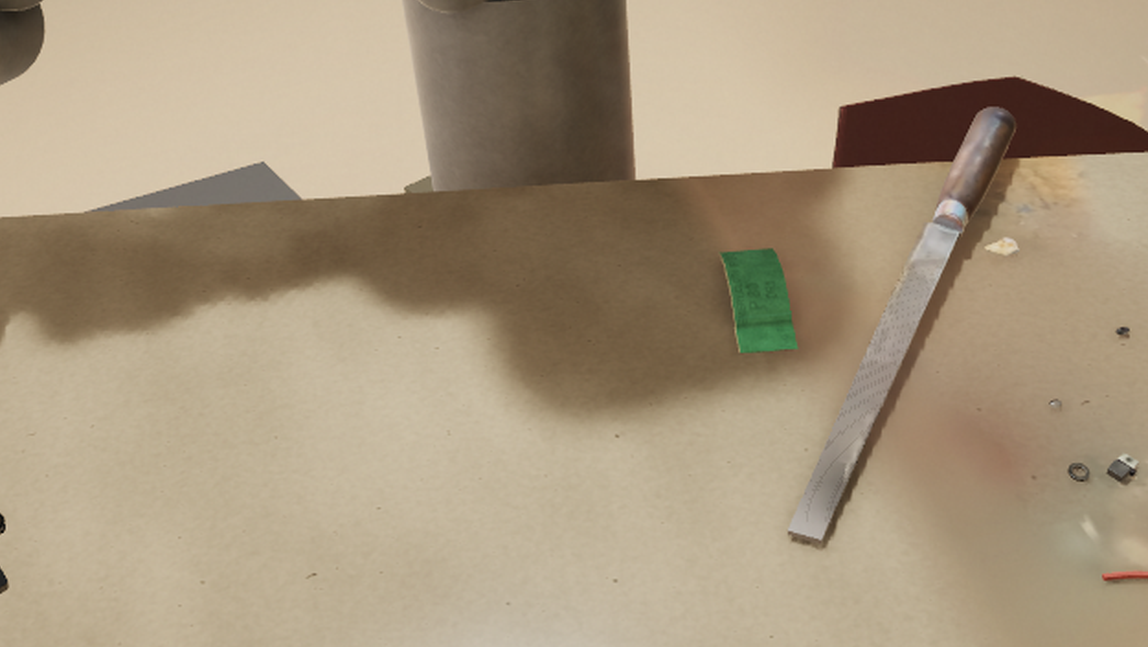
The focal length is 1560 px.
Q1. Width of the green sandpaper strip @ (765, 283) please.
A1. 0.036 meters.

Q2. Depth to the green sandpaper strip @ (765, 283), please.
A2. 1.025 meters.

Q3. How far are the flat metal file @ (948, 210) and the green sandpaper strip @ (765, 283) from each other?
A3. 0.133 meters.

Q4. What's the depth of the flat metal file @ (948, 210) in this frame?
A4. 1.036 meters.

